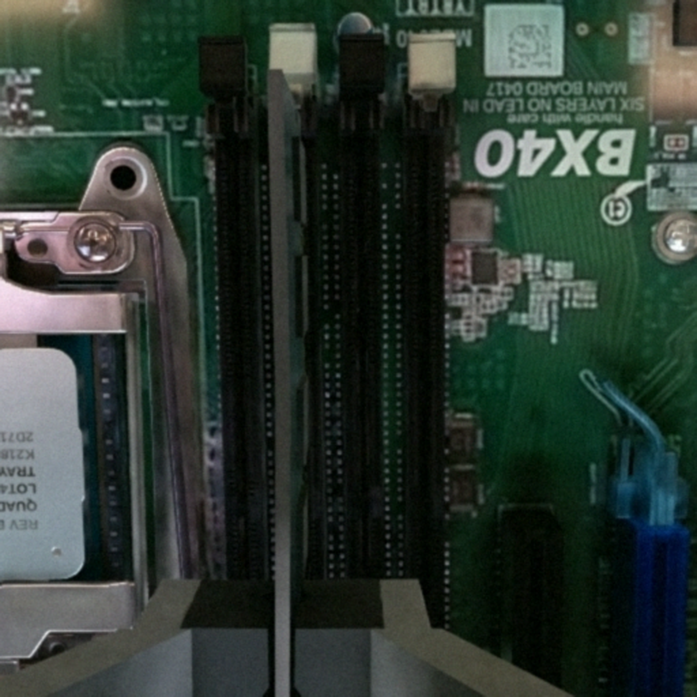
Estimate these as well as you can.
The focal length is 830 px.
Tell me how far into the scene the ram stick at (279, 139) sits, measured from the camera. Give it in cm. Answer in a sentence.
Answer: The estimated depth of the ram stick at (279, 139) from the camera is 8.2 cm.
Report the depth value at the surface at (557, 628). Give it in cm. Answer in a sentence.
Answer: Looking through the camera, the surface at (557, 628) is about 13.7 cm away.
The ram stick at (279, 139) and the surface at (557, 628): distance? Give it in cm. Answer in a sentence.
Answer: Going straight from the ram stick at (279, 139) to the surface at (557, 628) covers 9.5 cm.
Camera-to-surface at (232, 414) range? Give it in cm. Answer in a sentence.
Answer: From the viewpoint of this photo, the surface at (232, 414) is 13.7 cm away.
